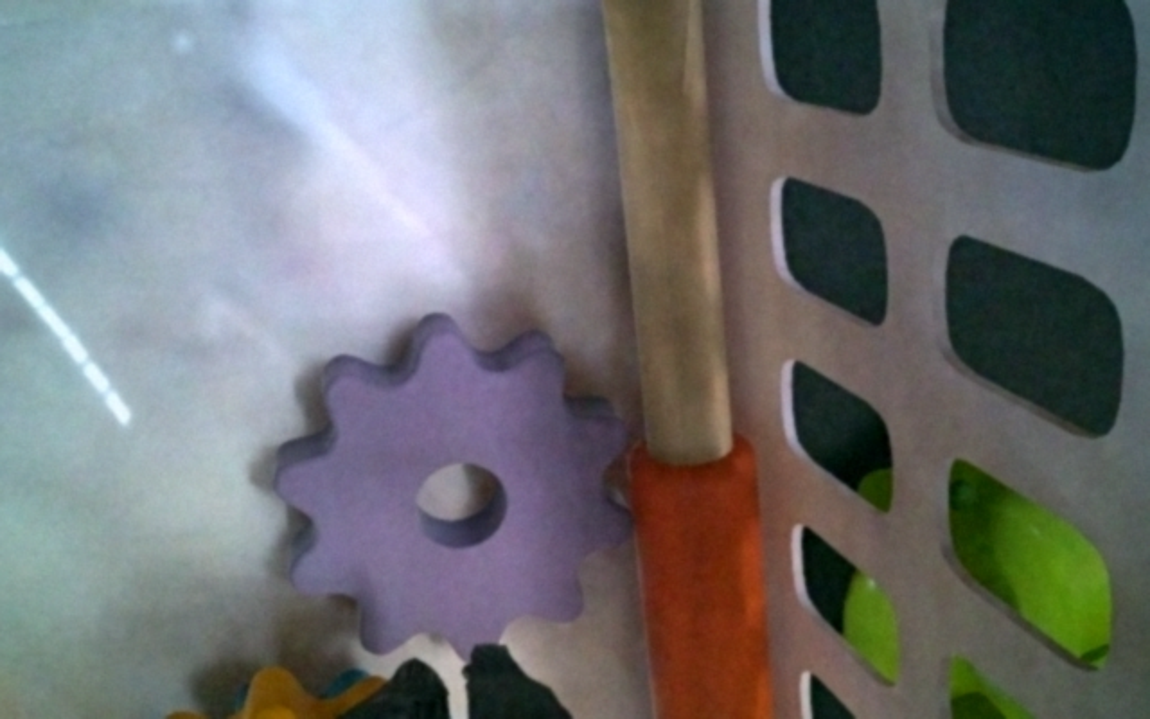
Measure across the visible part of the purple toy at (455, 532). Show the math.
Real size ≈ 5.3 cm
Edge pixels: (442, 312), (463, 661)
Size in pixels = sqrt((463 - 442)^2 + (661 - 312)^2) = 350 px
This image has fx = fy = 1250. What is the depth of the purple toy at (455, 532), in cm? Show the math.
Distance from the camera = focal length * real size / size in pixels = 1250 * 5.3 / 350 = 18.9 cm
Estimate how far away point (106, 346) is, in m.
0.170
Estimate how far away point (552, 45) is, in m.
0.171
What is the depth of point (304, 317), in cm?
17.5
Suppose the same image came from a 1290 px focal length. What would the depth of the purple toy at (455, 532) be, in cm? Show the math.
Distance from the camera = focal length * real size / size in pixels = 1290 * 5.3 / 350 = 19.5 cm
